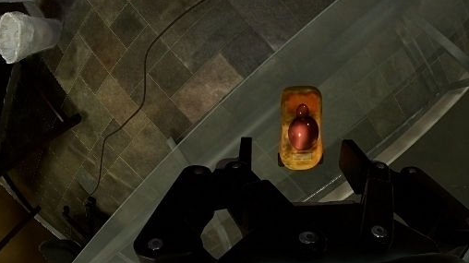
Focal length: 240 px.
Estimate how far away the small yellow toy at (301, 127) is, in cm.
20.4
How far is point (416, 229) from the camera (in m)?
0.101
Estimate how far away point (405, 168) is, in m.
0.118
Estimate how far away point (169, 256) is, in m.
0.064
